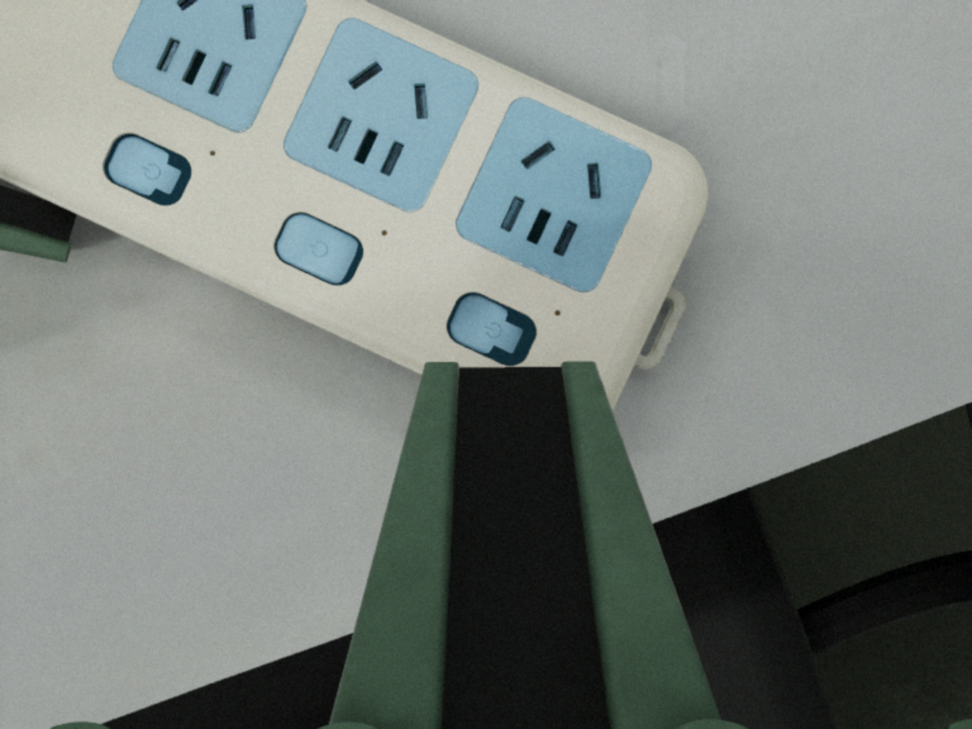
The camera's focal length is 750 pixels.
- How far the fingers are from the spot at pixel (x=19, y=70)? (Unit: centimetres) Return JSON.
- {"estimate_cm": 14.3}
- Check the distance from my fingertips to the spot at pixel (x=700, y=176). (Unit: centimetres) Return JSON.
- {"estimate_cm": 9.1}
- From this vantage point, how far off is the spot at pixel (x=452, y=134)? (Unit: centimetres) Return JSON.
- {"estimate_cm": 16.5}
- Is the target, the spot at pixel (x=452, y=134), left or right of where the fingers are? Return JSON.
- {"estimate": "left"}
